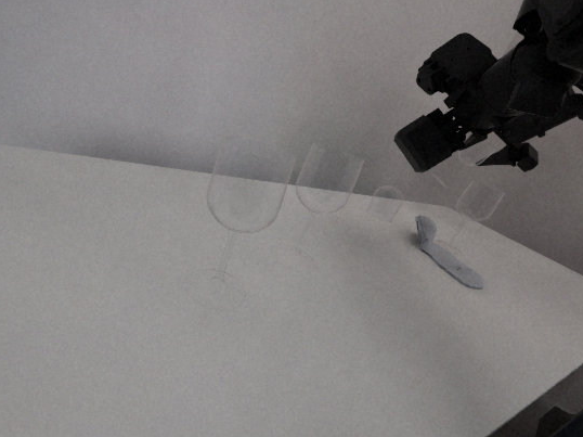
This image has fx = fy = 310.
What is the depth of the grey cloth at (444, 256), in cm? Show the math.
Real size ≈ 13.5 cm
Edges: (416, 224), (473, 289)
Size in pixels = √((473 − 416)² + (289 − 224)²) = 86 px
Depth = focal length × real size / size in pixels = 310 × 13.5 / 86 = 48.7 cm
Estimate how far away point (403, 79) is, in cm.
88.2
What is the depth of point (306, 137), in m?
0.838
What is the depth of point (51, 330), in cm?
19.2
